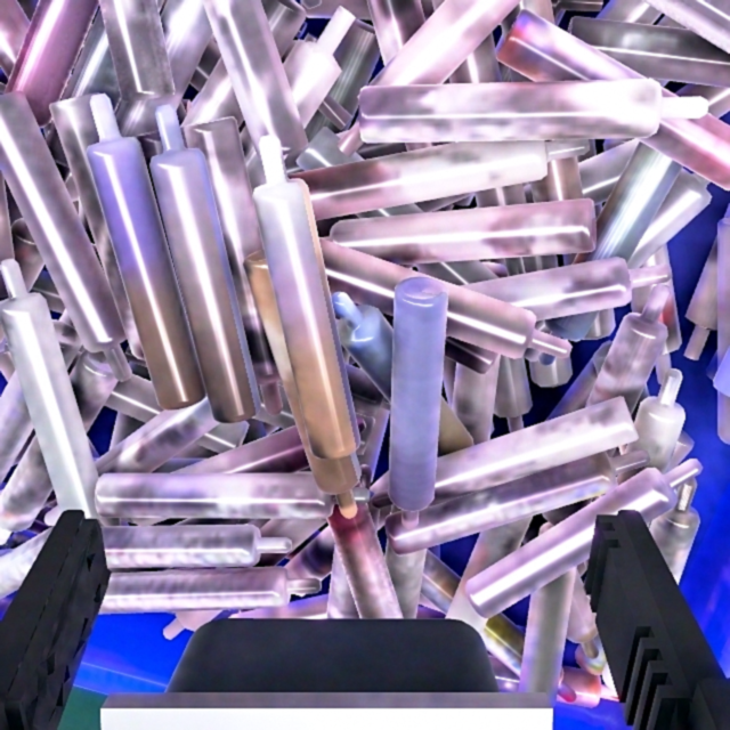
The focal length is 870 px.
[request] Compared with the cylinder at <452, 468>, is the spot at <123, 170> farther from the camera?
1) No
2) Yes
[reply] 1
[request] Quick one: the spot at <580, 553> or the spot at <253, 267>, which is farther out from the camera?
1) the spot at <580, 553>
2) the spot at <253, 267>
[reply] 1
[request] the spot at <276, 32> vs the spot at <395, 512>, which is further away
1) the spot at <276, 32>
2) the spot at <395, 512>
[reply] 2
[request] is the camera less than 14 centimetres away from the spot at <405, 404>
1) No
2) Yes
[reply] 1
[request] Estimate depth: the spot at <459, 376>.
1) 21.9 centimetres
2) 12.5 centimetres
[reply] 1
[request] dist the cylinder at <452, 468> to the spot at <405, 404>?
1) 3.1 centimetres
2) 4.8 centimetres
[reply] 1
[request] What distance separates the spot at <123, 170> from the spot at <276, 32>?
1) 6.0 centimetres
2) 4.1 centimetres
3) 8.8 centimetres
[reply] 2
